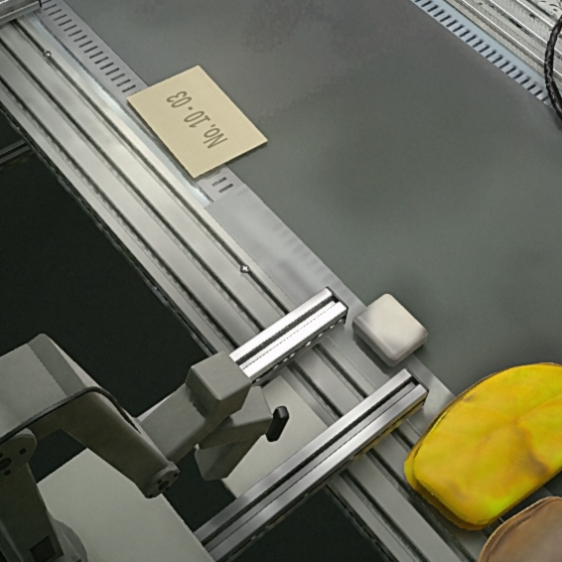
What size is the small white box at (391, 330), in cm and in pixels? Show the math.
Real size ~ 5.9 cm
Opposite edges: (367, 306), (412, 352)
Size in pixels = sqrt((412 - 367)**2 + (352 - 306)**2) = 64 px
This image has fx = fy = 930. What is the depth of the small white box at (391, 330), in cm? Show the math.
Depth = focal length * real size / size in pixels = 930 * 5.9 / 64 = 85.7 cm
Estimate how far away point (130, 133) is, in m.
0.993
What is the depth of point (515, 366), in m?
0.849
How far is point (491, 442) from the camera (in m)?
0.785
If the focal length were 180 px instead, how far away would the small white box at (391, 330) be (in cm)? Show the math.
Depth = focal length * real size / size in pixels = 180 * 5.9 / 64 = 16.6 cm
